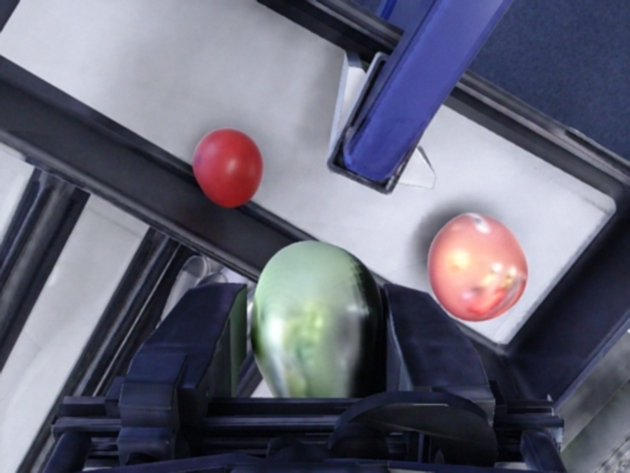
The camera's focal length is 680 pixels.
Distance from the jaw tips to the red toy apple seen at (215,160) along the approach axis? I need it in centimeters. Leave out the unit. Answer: 10.2
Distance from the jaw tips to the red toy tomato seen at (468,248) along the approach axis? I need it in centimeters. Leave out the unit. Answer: 9.6
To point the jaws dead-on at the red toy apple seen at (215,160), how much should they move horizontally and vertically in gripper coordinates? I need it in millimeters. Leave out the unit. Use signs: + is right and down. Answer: [-38, -14]
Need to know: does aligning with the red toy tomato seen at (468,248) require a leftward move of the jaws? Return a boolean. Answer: false
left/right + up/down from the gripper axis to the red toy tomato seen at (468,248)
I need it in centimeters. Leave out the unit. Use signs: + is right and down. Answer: [6.3, 2.1]
